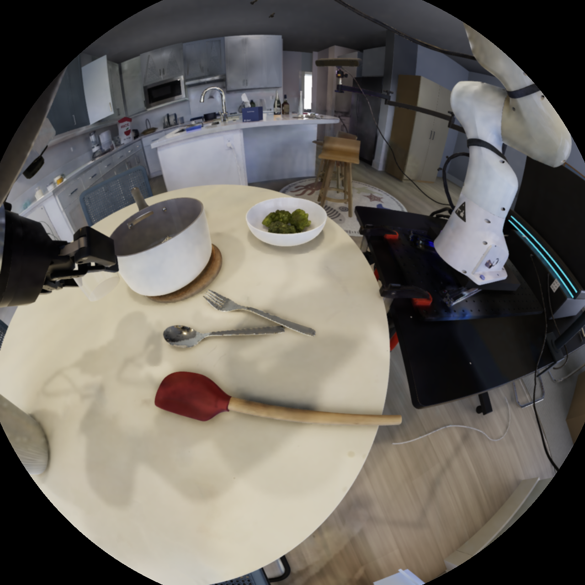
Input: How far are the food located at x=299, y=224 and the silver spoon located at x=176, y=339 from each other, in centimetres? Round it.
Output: 33 cm
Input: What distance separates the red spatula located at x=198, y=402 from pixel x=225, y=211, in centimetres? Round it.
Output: 52 cm
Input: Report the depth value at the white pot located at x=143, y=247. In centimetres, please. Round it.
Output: 41 cm
